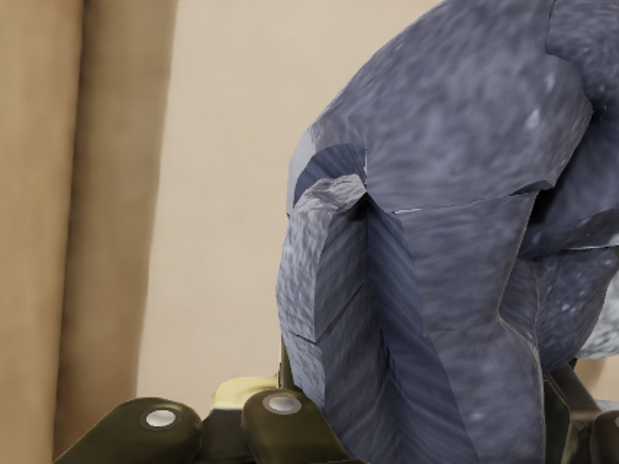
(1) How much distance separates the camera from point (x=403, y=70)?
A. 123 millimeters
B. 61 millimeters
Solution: A
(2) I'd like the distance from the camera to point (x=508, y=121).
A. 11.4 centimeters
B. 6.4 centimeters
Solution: A
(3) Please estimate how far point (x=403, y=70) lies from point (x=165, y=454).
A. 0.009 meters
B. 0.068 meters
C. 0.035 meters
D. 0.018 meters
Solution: B
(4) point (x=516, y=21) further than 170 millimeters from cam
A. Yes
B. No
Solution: B
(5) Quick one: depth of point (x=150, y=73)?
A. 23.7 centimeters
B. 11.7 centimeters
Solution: A
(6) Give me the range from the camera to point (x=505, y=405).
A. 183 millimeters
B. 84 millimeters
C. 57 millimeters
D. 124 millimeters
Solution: D
